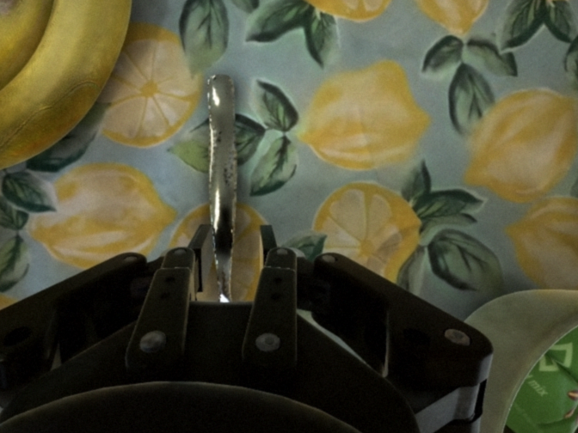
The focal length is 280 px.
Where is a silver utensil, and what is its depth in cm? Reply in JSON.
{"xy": [223, 250], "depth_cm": 17.0}
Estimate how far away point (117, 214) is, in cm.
17.9
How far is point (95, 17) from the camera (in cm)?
14.7
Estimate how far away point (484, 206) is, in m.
0.19
